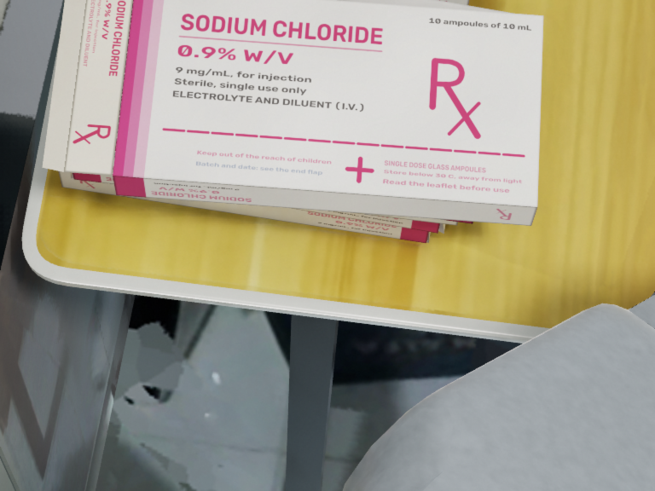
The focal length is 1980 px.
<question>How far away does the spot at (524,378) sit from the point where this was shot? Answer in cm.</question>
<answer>68.3 cm.</answer>
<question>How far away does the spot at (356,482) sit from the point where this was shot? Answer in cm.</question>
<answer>65.7 cm.</answer>
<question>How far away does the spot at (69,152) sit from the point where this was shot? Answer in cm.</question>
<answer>97.1 cm.</answer>
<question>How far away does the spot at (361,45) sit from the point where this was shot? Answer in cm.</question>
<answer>99.7 cm.</answer>
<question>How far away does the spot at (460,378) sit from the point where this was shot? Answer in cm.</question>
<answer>67.7 cm.</answer>
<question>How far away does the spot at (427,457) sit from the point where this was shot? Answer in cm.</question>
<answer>64.1 cm.</answer>
